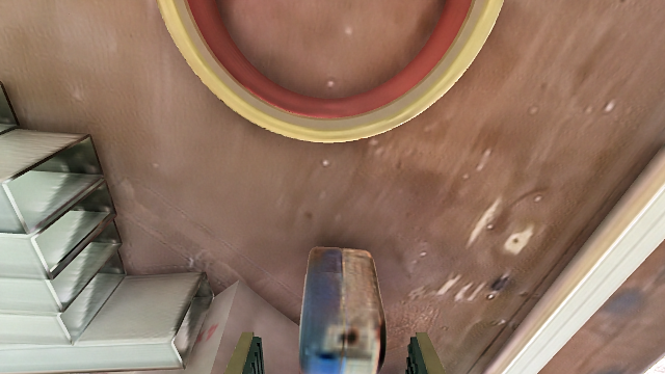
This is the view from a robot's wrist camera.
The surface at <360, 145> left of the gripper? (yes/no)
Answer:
no
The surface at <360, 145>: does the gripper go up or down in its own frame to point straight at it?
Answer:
up
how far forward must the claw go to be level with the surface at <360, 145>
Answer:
3.5 cm
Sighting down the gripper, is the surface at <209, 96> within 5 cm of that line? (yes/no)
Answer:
no
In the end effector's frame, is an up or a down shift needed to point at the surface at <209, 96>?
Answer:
up
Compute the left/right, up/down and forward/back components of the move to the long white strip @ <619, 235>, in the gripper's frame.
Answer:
right by 12.2 cm, then up by 3.3 cm, then forward by 2.9 cm
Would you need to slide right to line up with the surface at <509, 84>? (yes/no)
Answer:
yes
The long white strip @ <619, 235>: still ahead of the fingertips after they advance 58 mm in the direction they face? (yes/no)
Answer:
no
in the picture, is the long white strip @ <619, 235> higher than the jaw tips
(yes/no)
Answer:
yes
